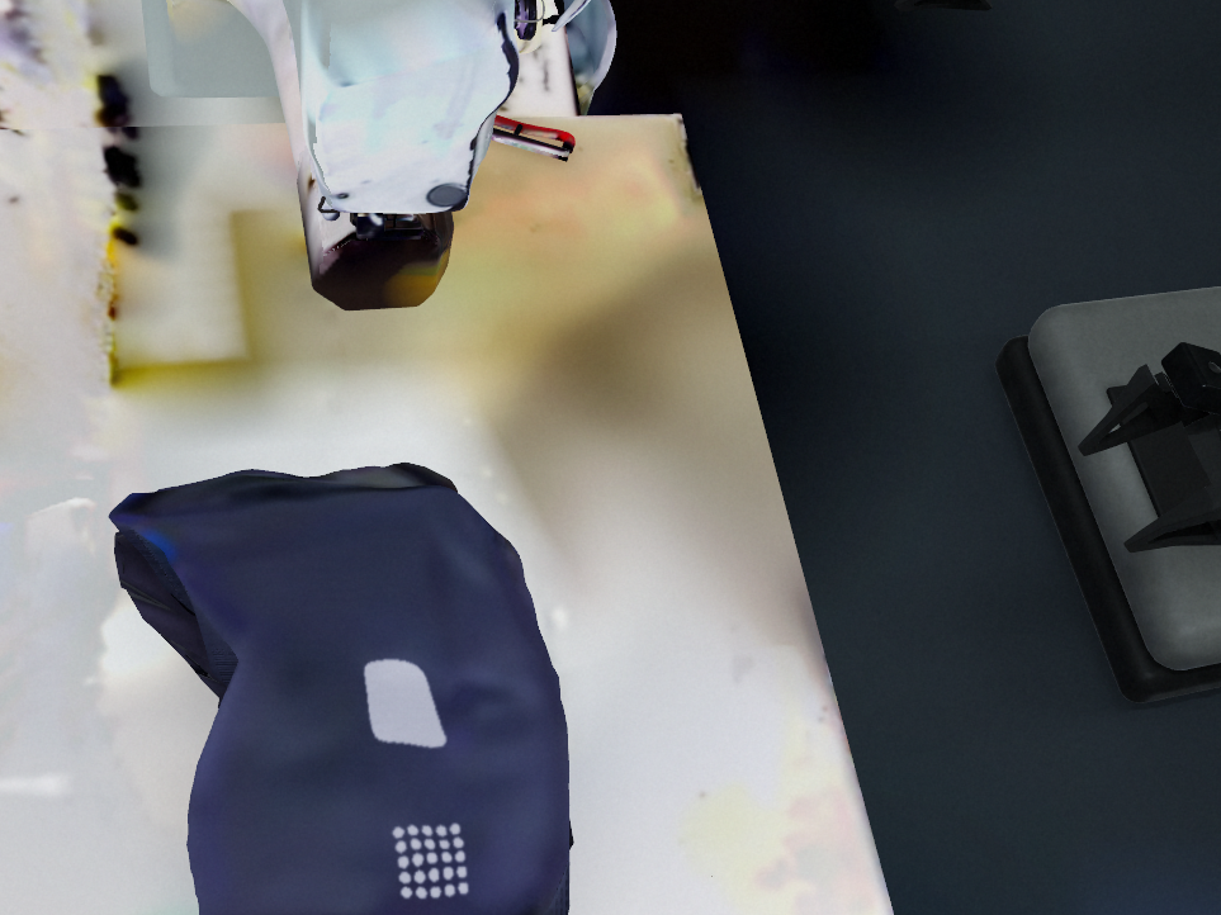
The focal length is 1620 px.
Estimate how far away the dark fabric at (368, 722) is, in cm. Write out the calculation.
Real size: about 17.7 cm
Endpoints: (197, 762), (558, 678)
Size in pixels = sqrt((558 - 197)^2 + (762 - 678)^2) = 371 px
Distance from the camera = focal length * real size / size in pixels = 1620 * 17.7 / 371 = 77.3 cm
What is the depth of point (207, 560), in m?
0.774
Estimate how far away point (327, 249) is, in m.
0.853
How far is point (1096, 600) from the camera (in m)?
1.904
